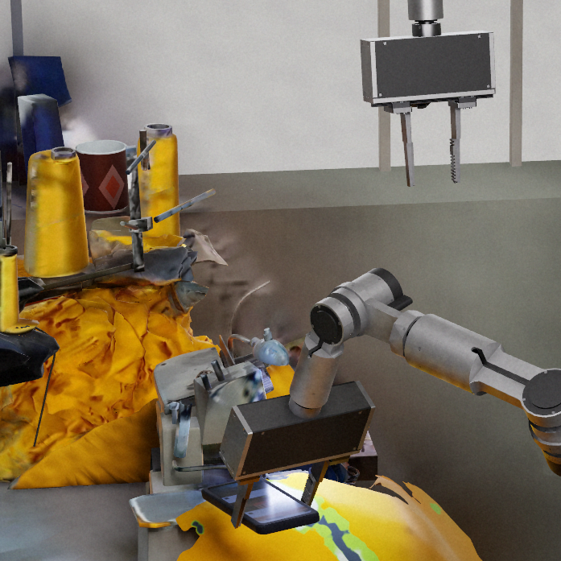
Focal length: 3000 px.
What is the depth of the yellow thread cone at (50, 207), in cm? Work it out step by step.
Physical size ≈ 16.6 cm
Endpoints: (45, 150), (57, 275)
Size in the image = √((57 − 45)² + (275 − 150)²) = 126 px
Distance = focal length × physical size ÷ size in the image = 3000 × 16.6 ÷ 126 = 395.2 cm
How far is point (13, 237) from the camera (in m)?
4.293
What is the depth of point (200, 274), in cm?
434.7
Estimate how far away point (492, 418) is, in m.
4.478
